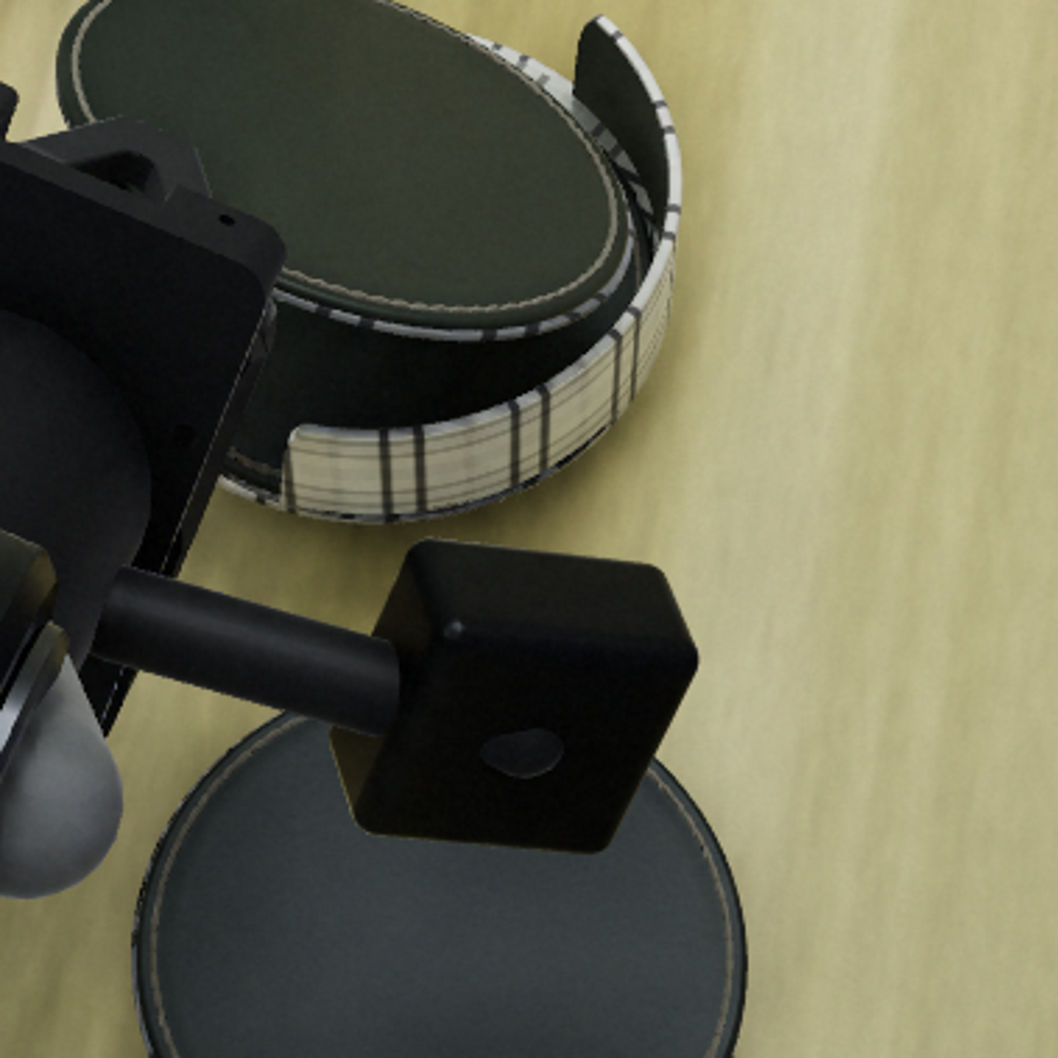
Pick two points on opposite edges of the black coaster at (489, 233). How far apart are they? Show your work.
Physical size ≈ 10.7 cm
Edges: (71, 16), (616, 289)
Size in the image = sqrt((616 - 71)^2 + (289 - 16)^2) = 610 px
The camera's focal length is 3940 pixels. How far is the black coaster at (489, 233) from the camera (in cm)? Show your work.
Distance from the camera = focal length * physical size / size in the image = 3940 * 10.7 / 610 = 69.1 cm
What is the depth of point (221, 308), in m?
0.558
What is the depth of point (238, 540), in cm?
72.6
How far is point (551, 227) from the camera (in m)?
0.686
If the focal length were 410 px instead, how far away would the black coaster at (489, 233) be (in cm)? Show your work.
Distance from the camera = focal length * physical size / size in the image = 410 * 10.7 / 610 = 7.2 cm
